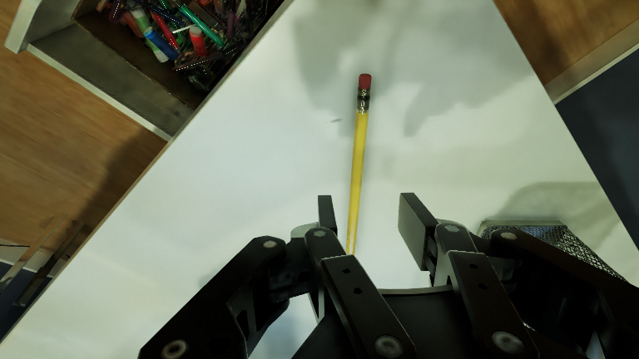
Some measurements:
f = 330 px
fingertip move to the green pen near (218, 41) (cm):
15.8 to the left, 10.3 up, 36.4 forward
jaw tips to the yellow pencil near (359, 142) forward along the gripper's pointing direction (cm):
5.2
lateral correction for the red marker near (172, 42):
left
lateral and vertical fingertip move to the spot at pixel (394, 220) (cm):
4.0 to the right, 4.8 down
the red glue stick near (197, 46) distance (gripper tips) (cm):
43.0
the blue glue stick near (167, 49) from gripper fingertips (cm):
44.8
the red marker near (172, 42) depth along approach from the fingertips (cm):
37.1
gripper-frame up/down to the red marker near (172, 42) (cm):
10.1 up
